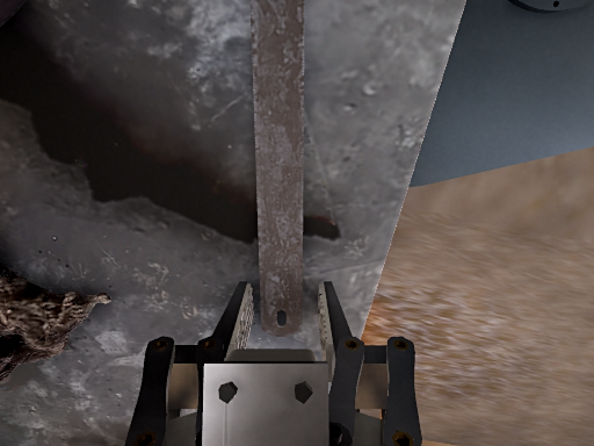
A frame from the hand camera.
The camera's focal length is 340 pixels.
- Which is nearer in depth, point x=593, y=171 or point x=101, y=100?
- Point x=101, y=100
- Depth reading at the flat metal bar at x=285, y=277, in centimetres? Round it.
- About 19 cm
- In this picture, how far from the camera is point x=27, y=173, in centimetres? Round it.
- About 18 cm
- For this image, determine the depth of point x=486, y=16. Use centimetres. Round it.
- About 40 cm
